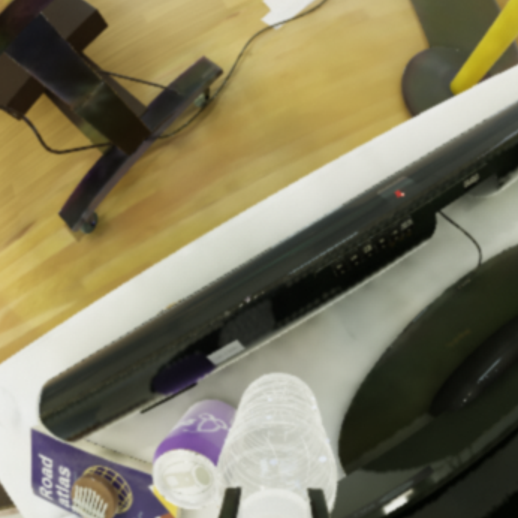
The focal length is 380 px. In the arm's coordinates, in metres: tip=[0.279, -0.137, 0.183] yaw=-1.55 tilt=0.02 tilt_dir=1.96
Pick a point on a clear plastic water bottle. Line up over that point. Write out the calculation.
Clear plastic water bottle: pixel (279, 419)
Spot straight below the gripper: (281, 397)
Gap right in the image ~ 0.001 m
Gap up in the image ~ 0.026 m (measured parallel to the ground, though from here the point appears below the landing spot)
Image right, in the arm's axes = (cos(yaw), sin(yaw)) = (cos(-1.55), sin(-1.55)) = (0.021, -1.000)
Image up, in the arm's axes = (-sin(yaw), cos(yaw)) = (1.000, 0.021)
Move = gap right * image right + gap up * image up = 0.001 * (0.021, -1.000) + 0.026 * (1.000, 0.021) = (0.026, 0.000) m
Target = tip + move = (0.279, -0.137) + (0.026, 0.000) = (0.305, -0.137) m
Length of the move = sqrt(0.026**2 + 0.000**2) = 0.026 m
Lined up already (within 0.02 m)? 0.026 >= 0.02, so no
